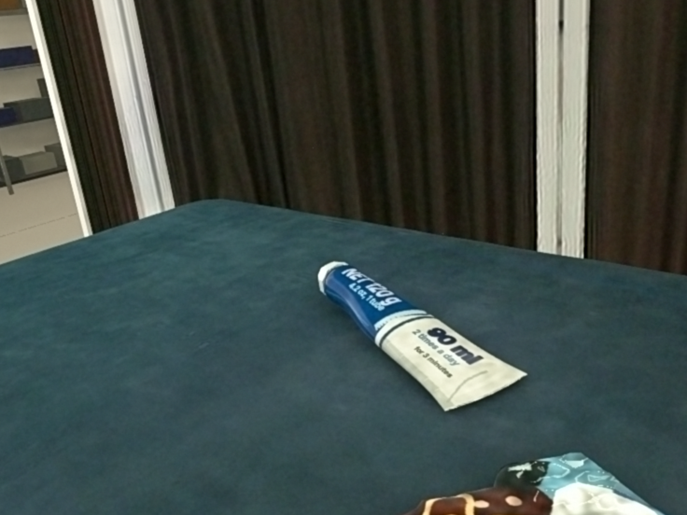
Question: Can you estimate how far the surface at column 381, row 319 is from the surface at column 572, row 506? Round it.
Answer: 18 centimetres

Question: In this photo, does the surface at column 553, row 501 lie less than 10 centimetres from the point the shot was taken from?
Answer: No

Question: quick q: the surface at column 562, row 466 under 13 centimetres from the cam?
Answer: No

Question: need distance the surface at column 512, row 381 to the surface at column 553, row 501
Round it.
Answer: 10 centimetres

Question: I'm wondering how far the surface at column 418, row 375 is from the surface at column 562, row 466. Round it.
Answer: 10 centimetres

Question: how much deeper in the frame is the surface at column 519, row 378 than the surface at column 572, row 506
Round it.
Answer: 10 centimetres

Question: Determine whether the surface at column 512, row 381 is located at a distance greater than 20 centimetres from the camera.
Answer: Yes

